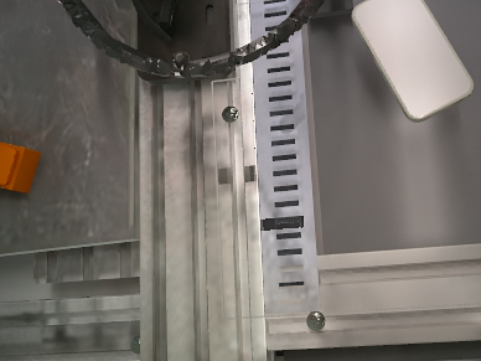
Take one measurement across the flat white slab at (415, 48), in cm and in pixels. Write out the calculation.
Real size ≈ 5.1 cm
Edges: (379, 70), (444, 33)
Apparent size = √((444 - 379)² + (70 - 33)²) = 75 px
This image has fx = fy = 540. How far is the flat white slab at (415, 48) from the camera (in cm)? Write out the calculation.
Depth = focal length × real size / apparent size = 540 × 5.1 / 75 = 36.7 cm
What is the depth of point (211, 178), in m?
0.388
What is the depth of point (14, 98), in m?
0.422
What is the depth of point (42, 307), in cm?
42.2
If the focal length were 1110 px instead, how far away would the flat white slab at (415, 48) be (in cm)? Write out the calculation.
Depth = focal length × real size / apparent size = 1110 × 5.1 / 75 = 75.5 cm
